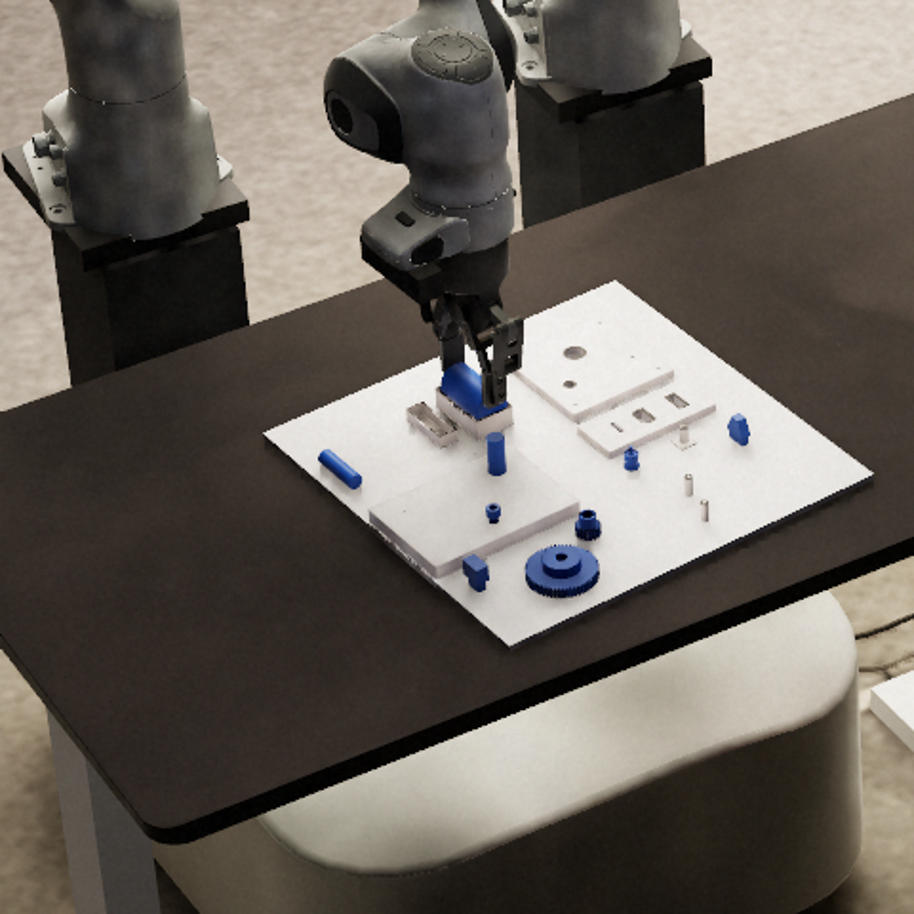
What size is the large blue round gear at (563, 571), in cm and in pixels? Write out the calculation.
Physical span ~ 6.2 cm
Edge pixels: (525, 571), (599, 571)
Span in pixels = 599 - 525 = 74 px
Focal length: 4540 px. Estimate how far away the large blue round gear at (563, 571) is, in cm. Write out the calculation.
Depth = focal length * physical span / span in pixels = 4540 * 6.2 / 74 = 380.4 cm
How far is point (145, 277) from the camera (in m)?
4.268
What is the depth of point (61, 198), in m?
4.296
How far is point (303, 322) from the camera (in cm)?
415.9
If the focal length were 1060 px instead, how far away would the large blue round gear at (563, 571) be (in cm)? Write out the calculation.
Depth = focal length * physical span / span in pixels = 1060 * 6.2 / 74 = 88.8 cm
